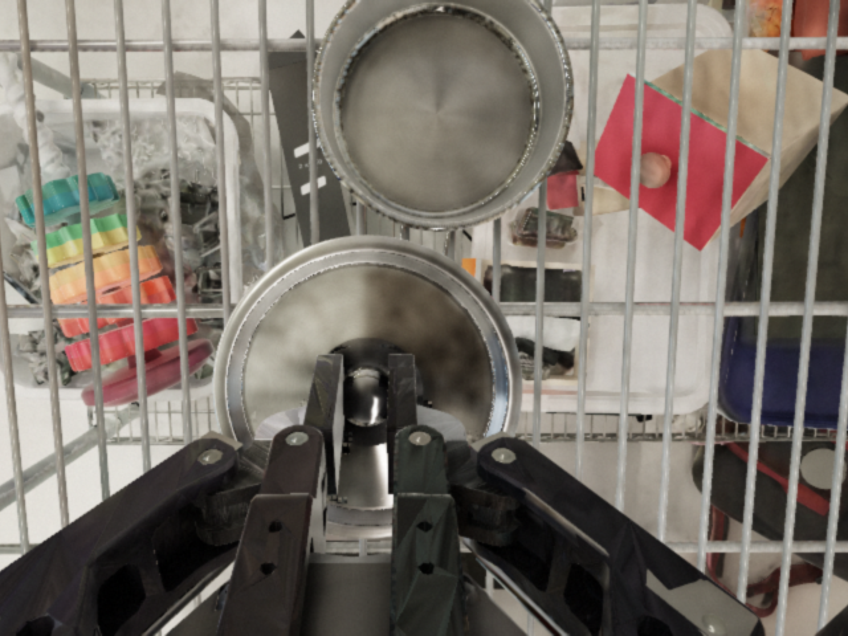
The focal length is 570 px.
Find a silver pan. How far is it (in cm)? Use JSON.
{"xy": [448, 111], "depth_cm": 24.2}
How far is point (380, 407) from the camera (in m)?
0.171
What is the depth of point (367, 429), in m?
0.182
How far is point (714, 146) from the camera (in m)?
0.389
